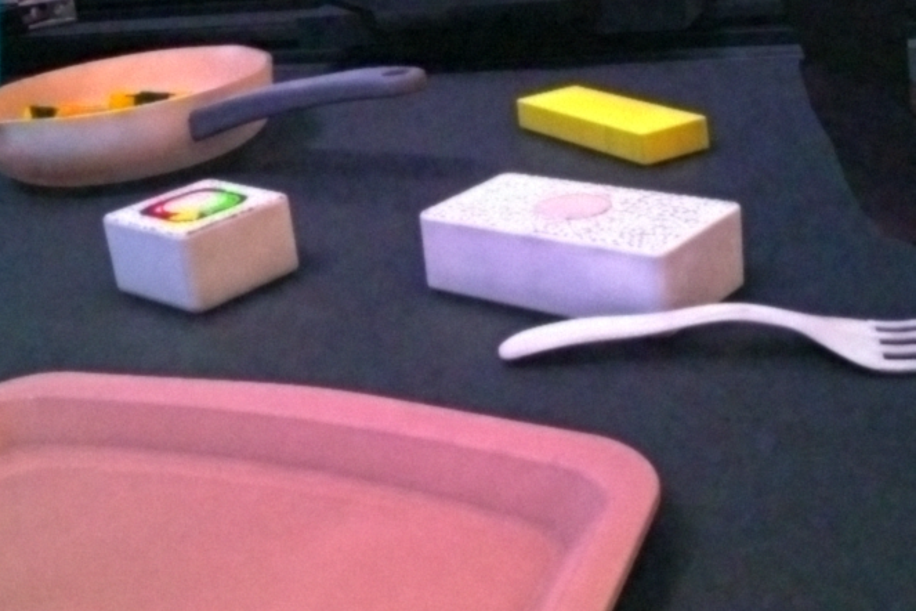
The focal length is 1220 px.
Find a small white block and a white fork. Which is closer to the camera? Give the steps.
Small white block: at (202, 237), depth ≈ 31.2 cm
White fork: at (861, 335), depth ≈ 25.0 cm
Depths: 25.0 < 31.2
Closer to the camera: white fork
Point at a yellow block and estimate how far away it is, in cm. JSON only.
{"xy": [587, 111], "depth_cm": 41.8}
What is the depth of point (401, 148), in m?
0.45
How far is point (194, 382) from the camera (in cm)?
25.4
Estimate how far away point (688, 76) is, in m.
0.49
